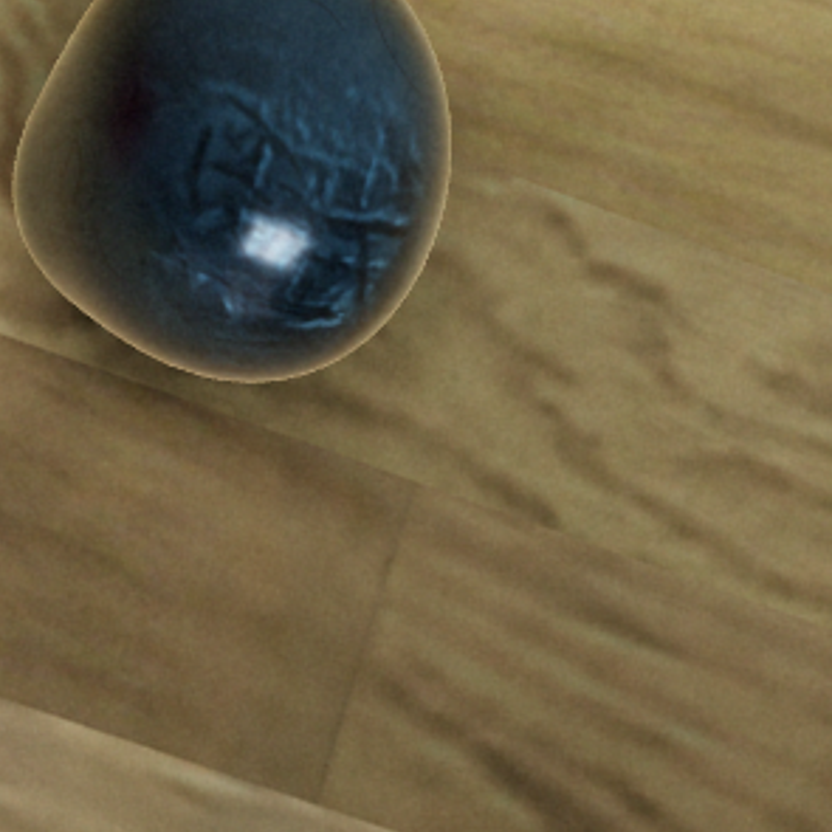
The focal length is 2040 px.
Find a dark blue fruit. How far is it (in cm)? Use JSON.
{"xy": [311, 190], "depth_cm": 25.0}
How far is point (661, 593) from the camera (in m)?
0.313
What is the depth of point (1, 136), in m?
0.308
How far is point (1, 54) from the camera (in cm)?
31.0
